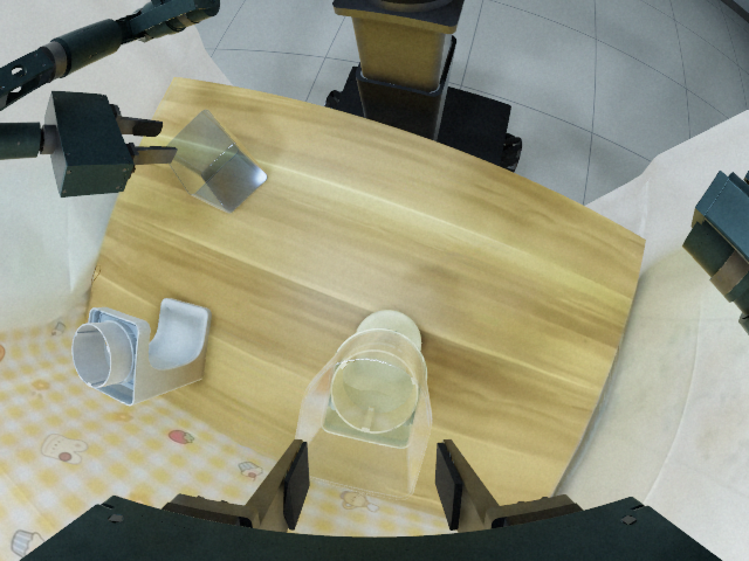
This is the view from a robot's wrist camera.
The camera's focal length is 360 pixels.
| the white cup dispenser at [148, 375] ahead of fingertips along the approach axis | 25 centimetres |
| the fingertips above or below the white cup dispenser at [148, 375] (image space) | Below |
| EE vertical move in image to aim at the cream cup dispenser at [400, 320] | Up |
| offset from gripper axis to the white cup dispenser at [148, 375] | Left: 30 centimetres / down: 3 centimetres |
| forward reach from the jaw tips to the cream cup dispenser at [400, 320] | 38 centimetres |
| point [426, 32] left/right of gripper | Right |
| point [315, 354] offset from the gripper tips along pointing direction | 40 centimetres |
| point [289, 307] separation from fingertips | 43 centimetres |
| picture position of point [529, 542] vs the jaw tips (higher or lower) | Lower |
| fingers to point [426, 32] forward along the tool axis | 19 centimetres |
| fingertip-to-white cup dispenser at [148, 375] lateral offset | Left: 30 centimetres |
